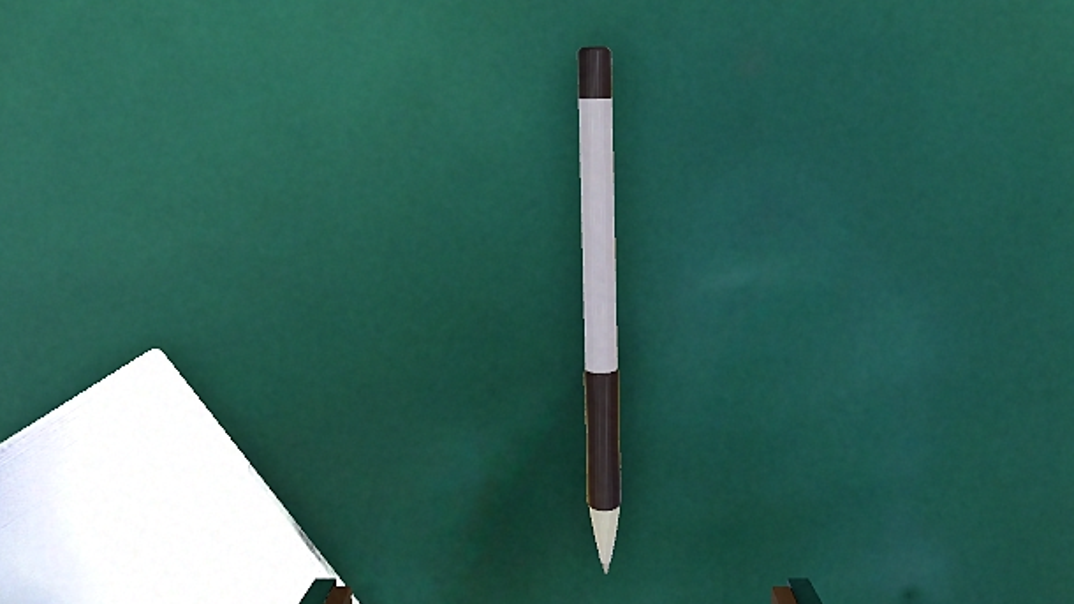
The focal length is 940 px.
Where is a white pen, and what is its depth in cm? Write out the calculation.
Location: (601, 465)
Opposite edges: (594, 47), (606, 573)
Apparent span = √((606 - 594)² + (573 - 47)²) = 526 px
Physical span ≈ 13.7 cm
Depth = focal length · physical span / apparent span = 940 · 13.7 / 526 = 24.5 cm
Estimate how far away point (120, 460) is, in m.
0.247
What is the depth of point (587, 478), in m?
0.249
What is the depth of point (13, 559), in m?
0.254
